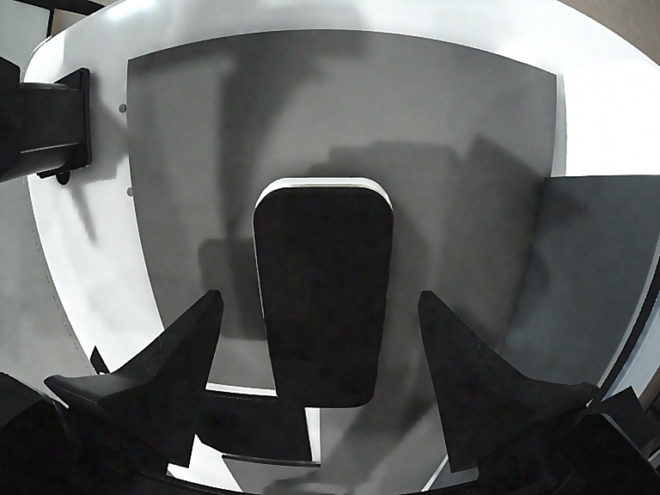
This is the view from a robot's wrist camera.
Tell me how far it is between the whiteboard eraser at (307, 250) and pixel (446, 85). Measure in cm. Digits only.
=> 10.4
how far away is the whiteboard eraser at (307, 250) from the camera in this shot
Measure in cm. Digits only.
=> 11.5
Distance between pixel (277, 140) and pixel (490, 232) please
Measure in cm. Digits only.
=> 12.4
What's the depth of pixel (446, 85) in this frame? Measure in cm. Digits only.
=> 11.7
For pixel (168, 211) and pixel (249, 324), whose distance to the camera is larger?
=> pixel (249, 324)
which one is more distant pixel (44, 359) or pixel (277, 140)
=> pixel (44, 359)
